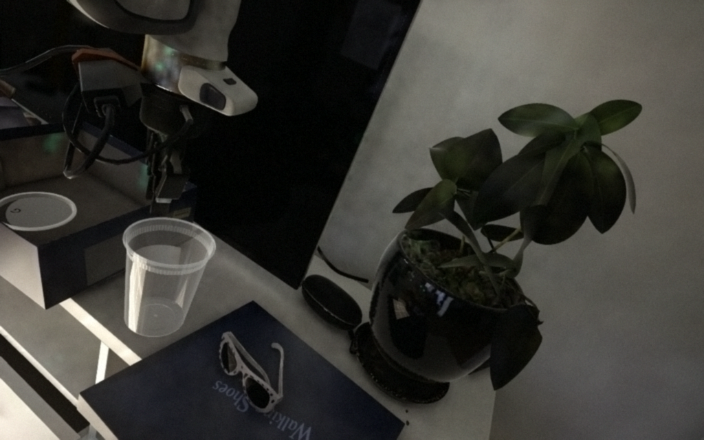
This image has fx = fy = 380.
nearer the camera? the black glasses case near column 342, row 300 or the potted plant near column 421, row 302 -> potted plant
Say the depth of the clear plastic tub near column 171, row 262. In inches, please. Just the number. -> 23.6
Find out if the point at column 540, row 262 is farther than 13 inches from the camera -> yes
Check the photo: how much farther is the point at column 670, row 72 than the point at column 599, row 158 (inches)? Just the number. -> 8.9
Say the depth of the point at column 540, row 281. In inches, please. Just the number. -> 31.1
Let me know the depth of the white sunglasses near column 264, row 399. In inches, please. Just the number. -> 18.6
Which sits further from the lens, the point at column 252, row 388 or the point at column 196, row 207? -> point at column 196, row 207
